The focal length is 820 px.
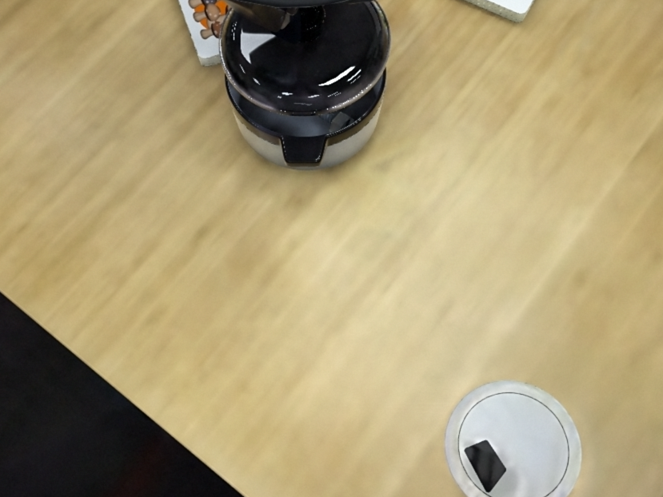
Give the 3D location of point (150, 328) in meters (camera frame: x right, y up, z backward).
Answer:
(-0.135, -0.059, -0.607)

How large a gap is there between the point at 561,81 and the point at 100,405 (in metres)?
1.078

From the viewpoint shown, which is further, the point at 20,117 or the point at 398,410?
the point at 20,117

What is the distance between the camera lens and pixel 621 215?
2.098ft

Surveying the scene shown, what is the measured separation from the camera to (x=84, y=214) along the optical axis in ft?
2.104

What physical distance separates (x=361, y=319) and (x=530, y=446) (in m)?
0.148

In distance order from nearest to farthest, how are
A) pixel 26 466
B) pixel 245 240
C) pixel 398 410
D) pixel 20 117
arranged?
pixel 398 410
pixel 245 240
pixel 20 117
pixel 26 466

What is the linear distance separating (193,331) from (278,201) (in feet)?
0.403

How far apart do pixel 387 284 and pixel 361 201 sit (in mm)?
71

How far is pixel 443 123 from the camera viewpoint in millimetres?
670

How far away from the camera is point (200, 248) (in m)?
0.630

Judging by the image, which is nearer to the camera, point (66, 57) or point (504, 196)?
point (504, 196)

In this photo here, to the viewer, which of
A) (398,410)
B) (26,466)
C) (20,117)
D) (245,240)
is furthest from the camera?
(26,466)

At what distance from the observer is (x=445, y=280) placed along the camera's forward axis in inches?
24.42

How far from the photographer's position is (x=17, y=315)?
1525mm

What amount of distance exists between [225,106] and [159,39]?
9.0 centimetres

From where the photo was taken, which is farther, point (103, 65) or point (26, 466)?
point (26, 466)

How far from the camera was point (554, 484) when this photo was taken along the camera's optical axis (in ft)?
1.849

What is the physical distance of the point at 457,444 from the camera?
0.573 m

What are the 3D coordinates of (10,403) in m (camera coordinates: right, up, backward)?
(-0.581, -0.280, -1.467)

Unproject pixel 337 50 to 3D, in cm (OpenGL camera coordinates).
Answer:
(0.5, 14.1, -58.2)

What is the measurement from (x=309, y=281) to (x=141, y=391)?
14.7cm

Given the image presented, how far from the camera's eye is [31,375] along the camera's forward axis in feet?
4.872
